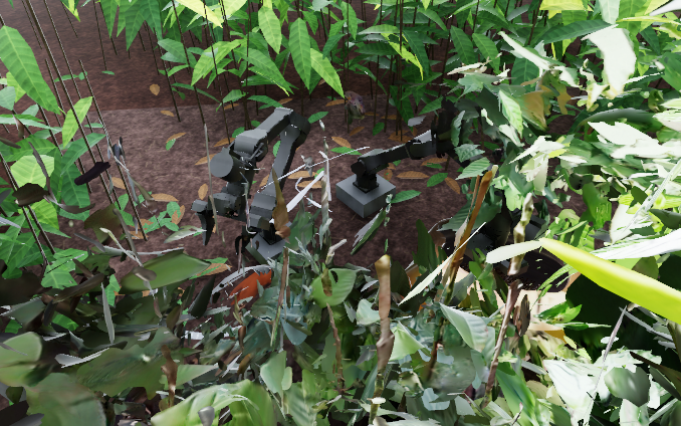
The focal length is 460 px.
**Camera distance of the spot at (404, 308) (millimetres)? Return JSON.**
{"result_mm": 672}

**Tell me the distance from the viewpoint to the leaf @ (662, 118). Answer in millimetres. Return JSON.**
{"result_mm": 523}

**Now find how far the leaf @ (662, 118) is from the spot at (309, 391). Answer in millimetres. Return JSON.**
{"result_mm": 533}

**Range to the spot at (413, 375) (millimetres)? Return JSON.**
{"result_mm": 574}

**How much further from the camera does the spot at (374, 82) appear to be than the spot at (237, 406) (millimetres)? Return JSON.**
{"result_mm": 1739}

**Is the spot at (309, 391) nearer the camera than the spot at (130, 90) is? Return JSON.**
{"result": true}

**Along the viewing direction, how far away is the spot at (318, 293) (millimetres)? Return JSON.**
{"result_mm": 666}

**For the log: distance between the spot at (404, 308) and the spot at (374, 82) (millimetres)? Return JSON.**
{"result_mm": 1681}

